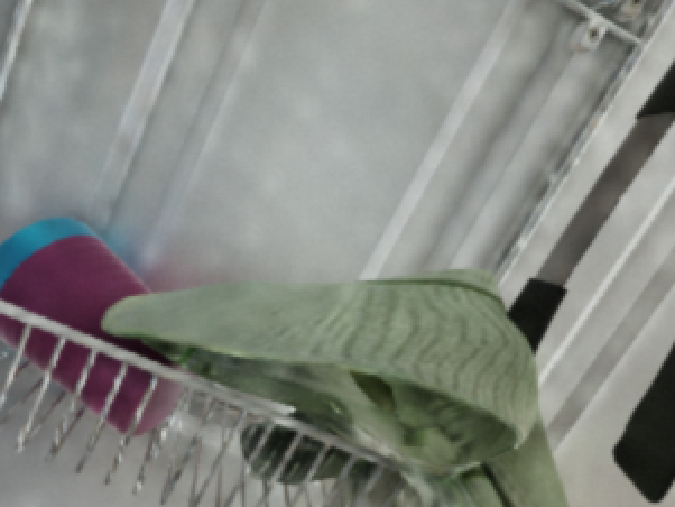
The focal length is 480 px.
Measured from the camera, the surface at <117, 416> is 0.196 meters away.
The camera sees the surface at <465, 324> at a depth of 0.200 meters.
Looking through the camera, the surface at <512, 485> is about 0.217 meters away.
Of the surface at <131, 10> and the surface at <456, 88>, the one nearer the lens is the surface at <131, 10>.
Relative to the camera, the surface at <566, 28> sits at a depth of 0.319 meters.
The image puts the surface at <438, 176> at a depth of 0.323 meters.
